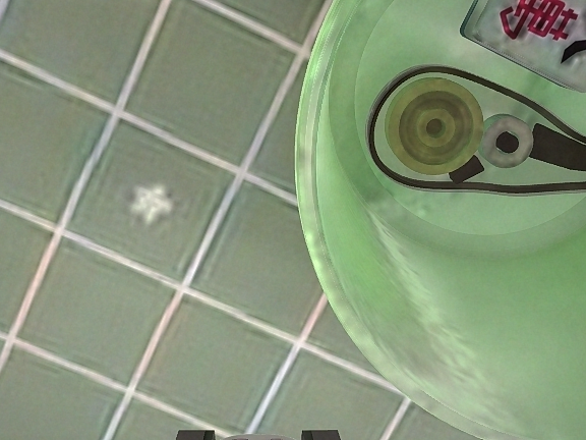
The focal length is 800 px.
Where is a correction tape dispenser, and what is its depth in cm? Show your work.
Pixel: (408, 129)
Edges: (365, 124), (585, 136)
Apparent span = √((585 − 365)² + (136 − 124)²) = 220 px
Real span ≈ 7.5 cm
Depth = focal length × real span / apparent span = 800 × 7.5 / 220 = 27.3 cm
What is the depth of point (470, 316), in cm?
25.0
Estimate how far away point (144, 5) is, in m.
0.272
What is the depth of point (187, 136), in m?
0.284
